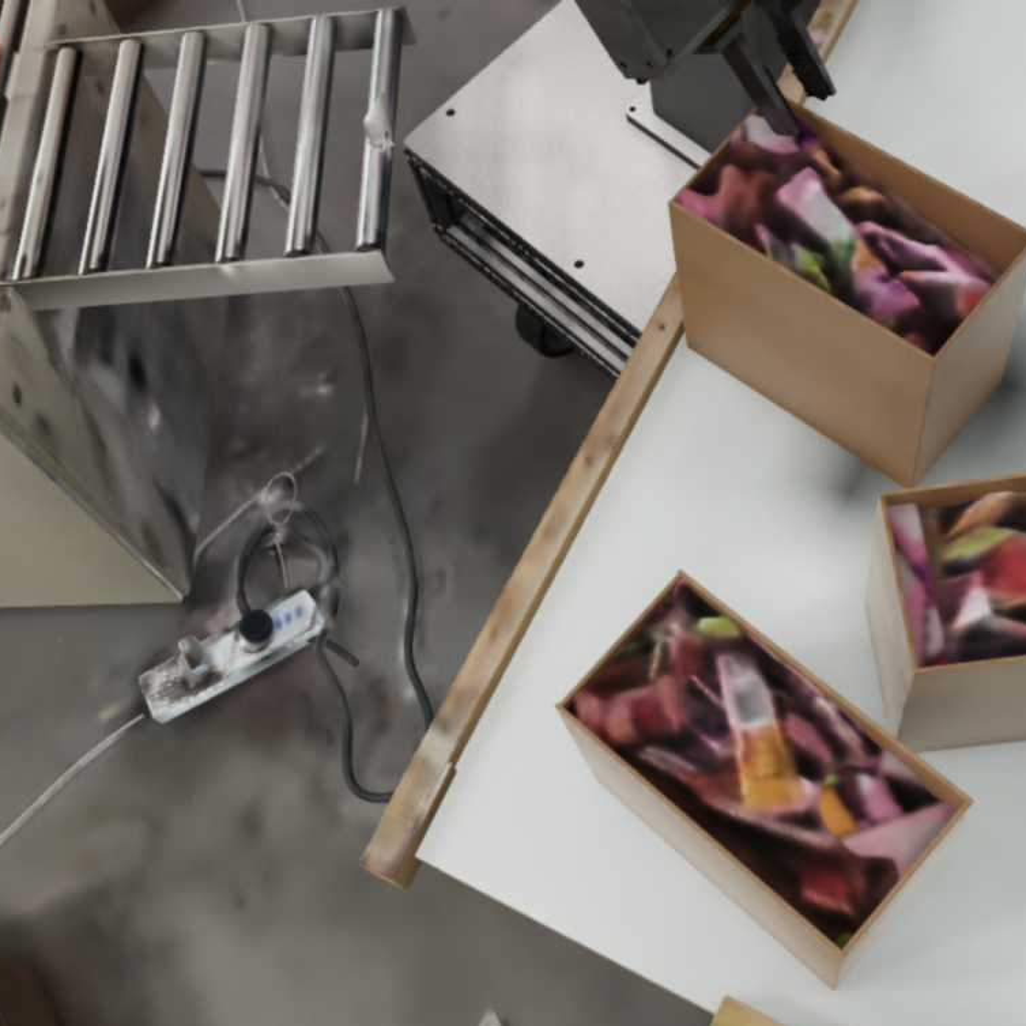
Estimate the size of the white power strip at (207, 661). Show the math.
Actual size ≈ 23.6 cm
Endpoints: (144, 696), (315, 604)
Apparent size = √((315 − 144)² + (696 − 604)²) = 194 px
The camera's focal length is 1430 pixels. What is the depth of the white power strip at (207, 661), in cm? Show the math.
Depth = focal length × actual size ÷ apparent size = 1430 × 23.6 ÷ 194 = 174.0 cm
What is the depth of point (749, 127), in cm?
90.7
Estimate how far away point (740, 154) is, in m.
0.91
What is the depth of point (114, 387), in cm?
154.6
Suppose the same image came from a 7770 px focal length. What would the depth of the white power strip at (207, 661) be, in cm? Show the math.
Depth = focal length × actual size ÷ apparent size = 7770 × 23.6 ÷ 194 = 945.2 cm
